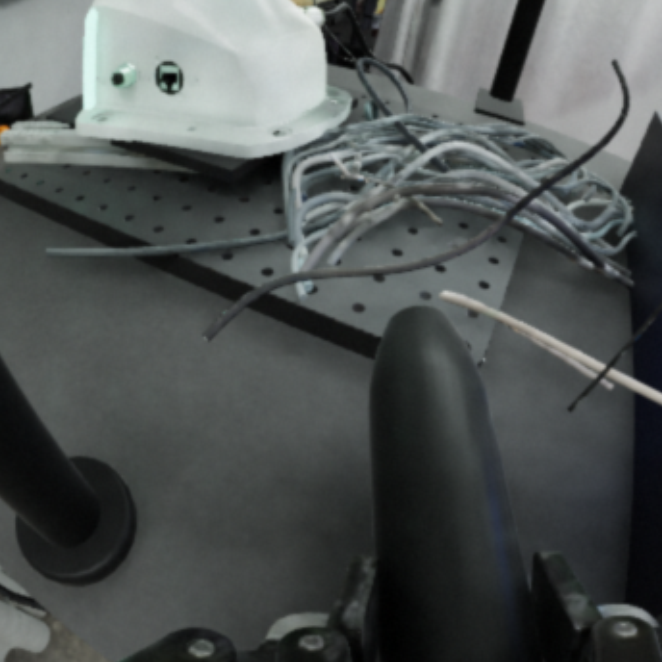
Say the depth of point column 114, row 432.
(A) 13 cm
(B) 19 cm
(B)
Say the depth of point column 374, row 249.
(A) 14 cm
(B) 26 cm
(B)
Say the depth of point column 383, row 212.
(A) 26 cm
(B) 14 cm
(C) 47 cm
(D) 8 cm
(A)
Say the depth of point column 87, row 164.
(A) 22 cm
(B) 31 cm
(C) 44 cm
(B)
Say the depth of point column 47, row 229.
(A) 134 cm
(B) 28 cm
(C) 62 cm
(B)
